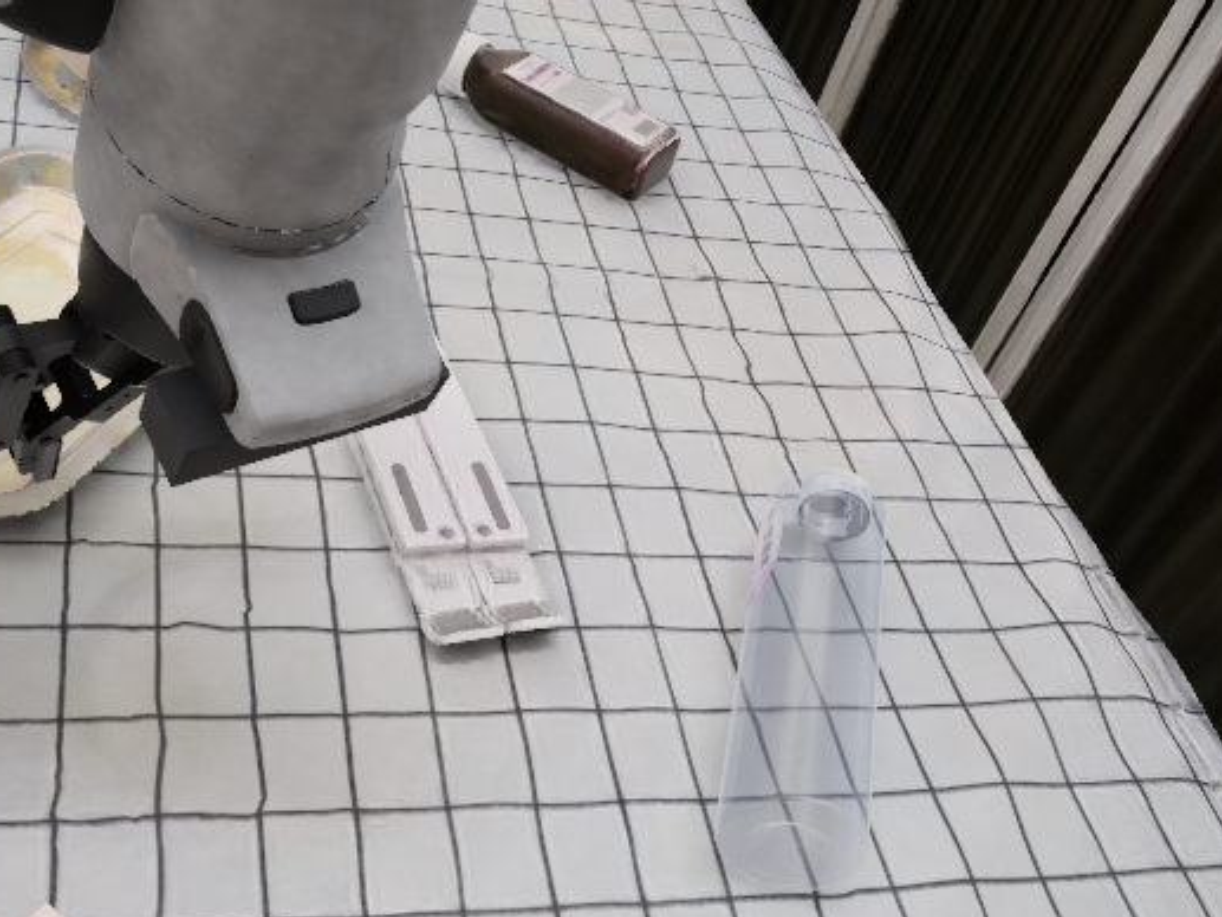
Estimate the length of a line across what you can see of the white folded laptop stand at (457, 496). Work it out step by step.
Actual span ~ 6.8 cm
Endpoints: (382, 530), (502, 477)
Span in pixels = sqrt((502 - 382)**2 + (530 - 477)**2) = 131 px
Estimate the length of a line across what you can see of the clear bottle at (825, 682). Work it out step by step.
Actual span ~ 5.9 cm
Endpoints: (737, 677), (876, 685)
Span in pixels = sqrt((876 - 737)**2 + (685 - 677)**2) = 139 px
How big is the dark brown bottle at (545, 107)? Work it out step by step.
Actual span ~ 15.3 cm
Endpoints: (468, 66), (668, 174)
Span in pixels = sqrt((668 - 468)**2 + (174 - 66)**2) = 227 px
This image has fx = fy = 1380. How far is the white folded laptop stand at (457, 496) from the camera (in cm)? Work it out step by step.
Distance = focal length * actual span / span in pixels = 1380 * 6.8 / 131 = 71.6 cm
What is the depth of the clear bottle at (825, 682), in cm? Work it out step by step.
Distance = focal length * actual span / span in pixels = 1380 * 5.9 / 139 = 58.6 cm
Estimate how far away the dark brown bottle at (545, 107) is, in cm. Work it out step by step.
Distance = focal length * actual span / span in pixels = 1380 * 15.3 / 227 = 93.0 cm
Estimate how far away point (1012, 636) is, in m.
0.716
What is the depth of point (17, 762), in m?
0.537
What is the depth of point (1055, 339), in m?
1.174
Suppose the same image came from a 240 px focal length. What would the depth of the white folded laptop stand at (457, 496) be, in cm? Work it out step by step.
Distance = focal length * actual span / span in pixels = 240 * 6.8 / 131 = 12.5 cm
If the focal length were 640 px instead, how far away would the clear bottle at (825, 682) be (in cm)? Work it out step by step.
Distance = focal length * actual span / span in pixels = 640 * 5.9 / 139 = 27.2 cm
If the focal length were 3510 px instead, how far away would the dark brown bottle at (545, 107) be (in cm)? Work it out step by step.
Distance = focal length * actual span / span in pixels = 3510 * 15.3 / 227 = 236.6 cm
